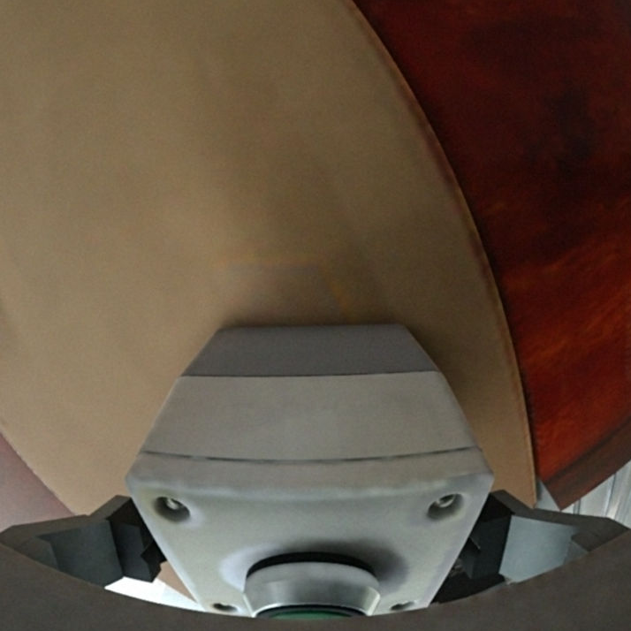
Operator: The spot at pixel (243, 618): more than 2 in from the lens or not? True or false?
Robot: False.
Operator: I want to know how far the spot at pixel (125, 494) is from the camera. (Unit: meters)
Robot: Looks like 0.156 m.
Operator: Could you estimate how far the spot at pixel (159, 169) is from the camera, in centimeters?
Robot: The depth is 10.0 cm.
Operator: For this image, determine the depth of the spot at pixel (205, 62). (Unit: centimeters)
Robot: The camera is 8.8 cm from the spot at pixel (205, 62).
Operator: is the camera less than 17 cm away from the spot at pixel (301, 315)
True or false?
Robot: True.
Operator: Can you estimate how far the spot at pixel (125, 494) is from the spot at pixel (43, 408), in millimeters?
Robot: 67 mm or so.
